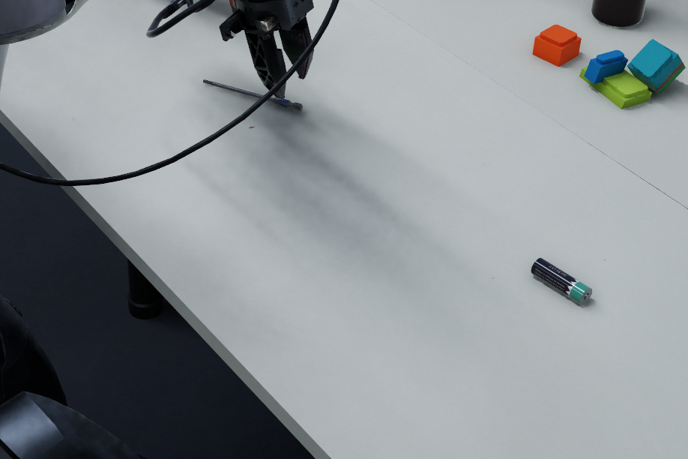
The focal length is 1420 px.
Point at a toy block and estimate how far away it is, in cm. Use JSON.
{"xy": [616, 81], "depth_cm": 129.8}
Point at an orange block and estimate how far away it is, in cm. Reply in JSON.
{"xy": [559, 46], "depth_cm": 133.6}
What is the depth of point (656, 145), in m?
1.24
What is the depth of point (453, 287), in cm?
107.6
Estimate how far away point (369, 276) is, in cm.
108.4
